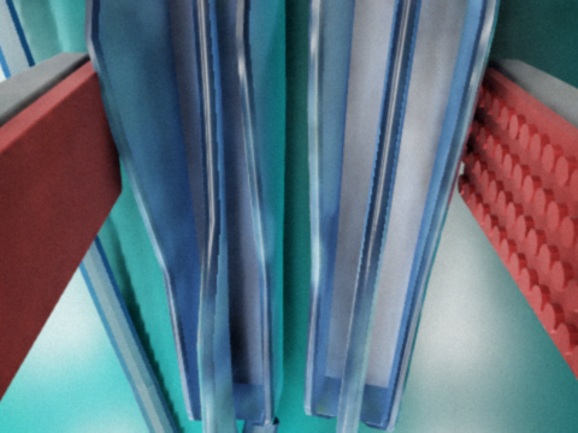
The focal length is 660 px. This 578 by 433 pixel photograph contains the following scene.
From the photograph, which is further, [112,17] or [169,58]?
[169,58]

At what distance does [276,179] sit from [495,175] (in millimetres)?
38

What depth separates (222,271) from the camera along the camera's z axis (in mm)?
114

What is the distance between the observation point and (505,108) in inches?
3.36

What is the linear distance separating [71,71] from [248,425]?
7.7 centimetres

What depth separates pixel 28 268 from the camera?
0.07 metres

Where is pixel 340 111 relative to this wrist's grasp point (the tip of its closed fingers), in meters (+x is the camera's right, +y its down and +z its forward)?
(0.008, -0.003, 0.002)

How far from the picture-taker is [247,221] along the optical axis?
0.412 ft

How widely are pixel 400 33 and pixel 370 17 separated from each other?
1.2 cm

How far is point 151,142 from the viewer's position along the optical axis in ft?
0.35

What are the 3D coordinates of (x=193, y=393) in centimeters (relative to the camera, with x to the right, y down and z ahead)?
(-1.9, 3.4, 12.9)

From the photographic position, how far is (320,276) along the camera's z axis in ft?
0.37

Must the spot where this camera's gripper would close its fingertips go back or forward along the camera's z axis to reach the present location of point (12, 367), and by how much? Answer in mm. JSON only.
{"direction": "back", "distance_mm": 42}

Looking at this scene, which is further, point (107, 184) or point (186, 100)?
point (186, 100)

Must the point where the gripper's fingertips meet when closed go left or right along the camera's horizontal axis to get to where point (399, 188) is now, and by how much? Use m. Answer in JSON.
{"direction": "right", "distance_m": 0.019}

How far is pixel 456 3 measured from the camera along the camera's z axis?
10.6cm

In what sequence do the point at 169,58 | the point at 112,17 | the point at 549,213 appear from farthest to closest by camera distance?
the point at 169,58 → the point at 112,17 → the point at 549,213

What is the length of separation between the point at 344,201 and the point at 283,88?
2.3 centimetres

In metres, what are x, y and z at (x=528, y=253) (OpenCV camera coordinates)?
(0.029, 0.004, 0.080)

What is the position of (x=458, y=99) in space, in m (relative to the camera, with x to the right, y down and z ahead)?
(0.023, -0.016, 0.092)

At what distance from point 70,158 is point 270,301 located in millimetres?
48

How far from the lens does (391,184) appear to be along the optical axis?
0.349 feet

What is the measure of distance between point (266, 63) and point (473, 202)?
0.123 ft

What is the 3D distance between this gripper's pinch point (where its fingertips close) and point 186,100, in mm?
24

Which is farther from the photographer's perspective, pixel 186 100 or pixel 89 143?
pixel 186 100

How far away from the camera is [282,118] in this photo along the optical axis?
0.378 ft

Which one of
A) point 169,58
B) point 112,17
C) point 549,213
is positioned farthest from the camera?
point 169,58
